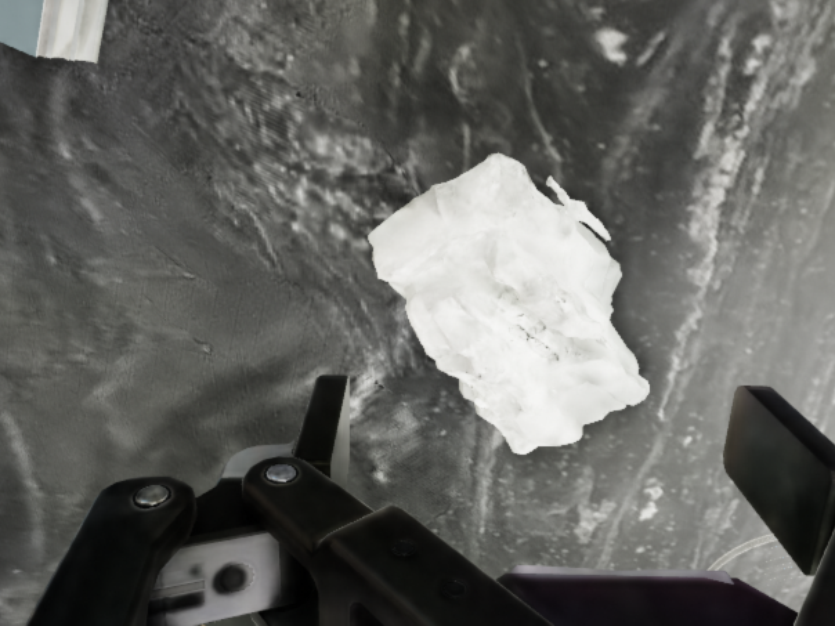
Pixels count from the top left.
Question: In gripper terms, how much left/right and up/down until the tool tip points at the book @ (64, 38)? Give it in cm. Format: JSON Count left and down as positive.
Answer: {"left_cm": 15.3, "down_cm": -8.5}

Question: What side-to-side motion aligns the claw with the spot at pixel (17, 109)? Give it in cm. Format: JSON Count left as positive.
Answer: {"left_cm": 18.8}

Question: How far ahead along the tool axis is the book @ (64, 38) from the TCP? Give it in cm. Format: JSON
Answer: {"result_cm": 11.4}

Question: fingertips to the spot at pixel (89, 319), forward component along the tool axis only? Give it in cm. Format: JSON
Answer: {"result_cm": 13.7}

